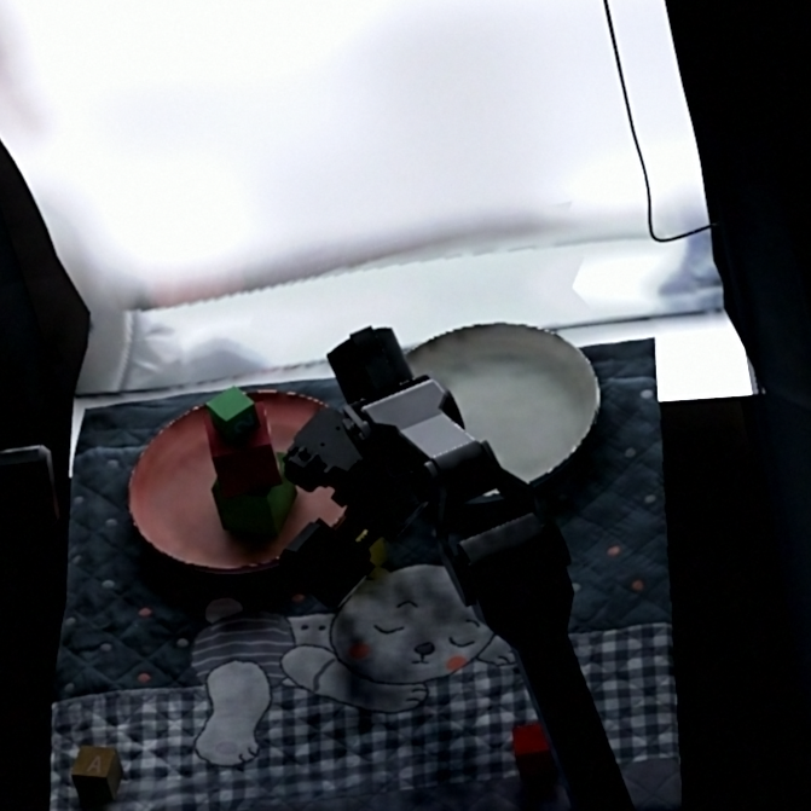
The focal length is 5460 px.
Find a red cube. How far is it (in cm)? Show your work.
Position in the image: (243, 465)
Edges: (211, 457), (274, 442)
Apparent span = √((274 - 211)² + (457 - 442)²) = 65 px
Real span ≈ 5.2 cm
Depth = focal length · real span / apparent span = 5460 · 5.2 / 65 = 436.8 cm
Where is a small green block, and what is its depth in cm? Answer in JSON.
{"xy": [243, 421], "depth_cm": 440.4}
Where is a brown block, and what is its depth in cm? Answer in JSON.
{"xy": [105, 770], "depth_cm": 429.8}
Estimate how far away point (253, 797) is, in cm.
429.2
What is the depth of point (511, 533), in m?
3.964
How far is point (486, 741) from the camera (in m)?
4.289
